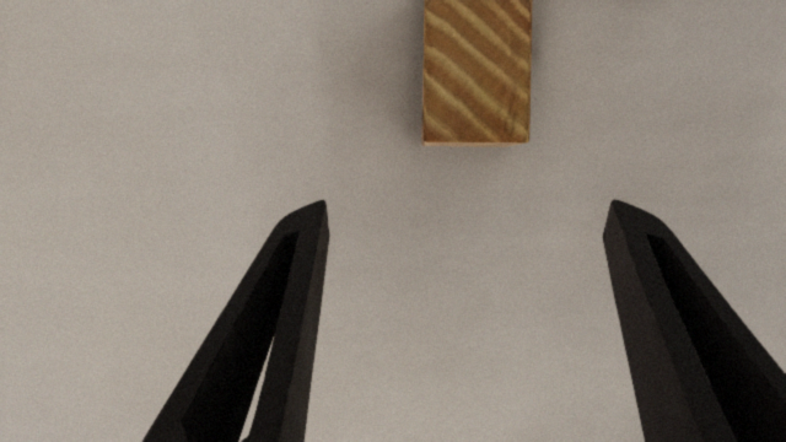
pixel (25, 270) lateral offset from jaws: 6 in left.
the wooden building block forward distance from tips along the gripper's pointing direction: 2 in.
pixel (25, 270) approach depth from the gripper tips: 3 in.
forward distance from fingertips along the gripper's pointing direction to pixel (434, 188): 3 in.
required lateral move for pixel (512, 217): Right.
